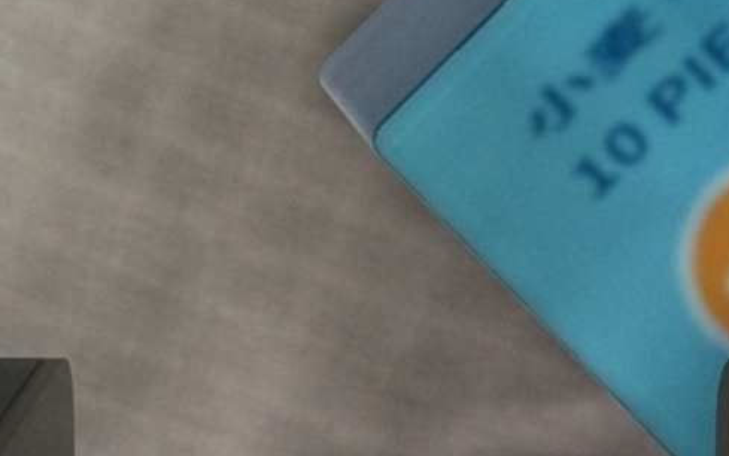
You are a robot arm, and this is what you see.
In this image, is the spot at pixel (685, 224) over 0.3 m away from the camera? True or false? false
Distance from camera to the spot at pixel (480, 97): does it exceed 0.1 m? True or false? true
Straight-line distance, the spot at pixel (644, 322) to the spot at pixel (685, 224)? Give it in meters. 0.009 m
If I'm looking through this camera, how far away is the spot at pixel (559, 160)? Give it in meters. 0.152 m
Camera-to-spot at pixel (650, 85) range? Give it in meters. 0.151 m
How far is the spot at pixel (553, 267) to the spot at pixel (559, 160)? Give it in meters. 0.009 m
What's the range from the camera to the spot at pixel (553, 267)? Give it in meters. 0.153 m
